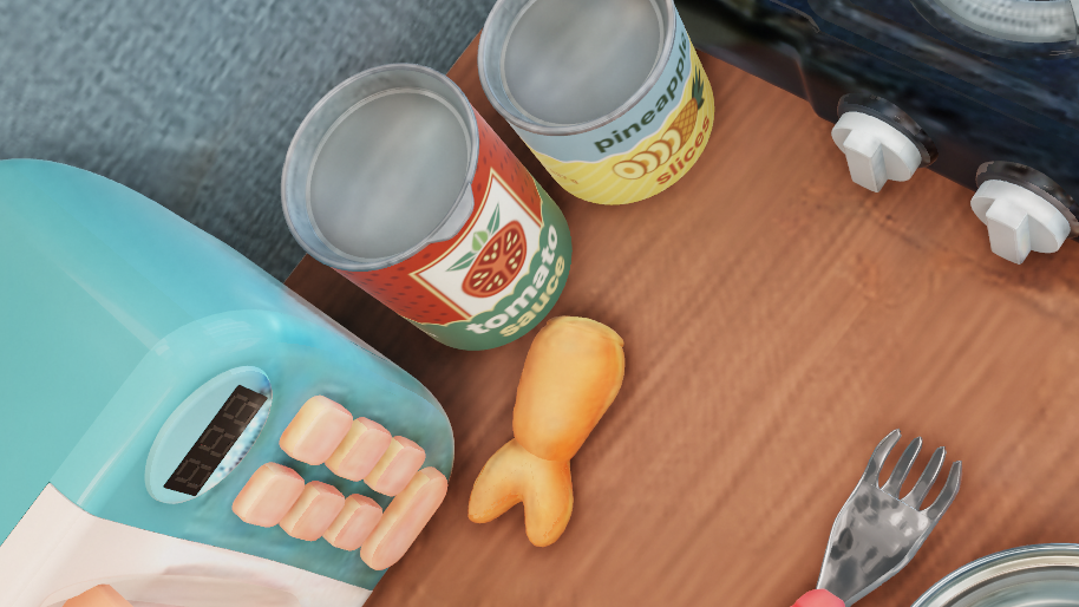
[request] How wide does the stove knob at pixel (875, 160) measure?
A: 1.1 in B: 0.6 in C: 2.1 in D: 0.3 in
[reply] A: 1.1 in
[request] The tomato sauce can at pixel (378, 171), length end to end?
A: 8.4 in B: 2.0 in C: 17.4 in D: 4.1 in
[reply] D: 4.1 in
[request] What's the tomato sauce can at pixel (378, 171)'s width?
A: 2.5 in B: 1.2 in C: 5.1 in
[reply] A: 2.5 in
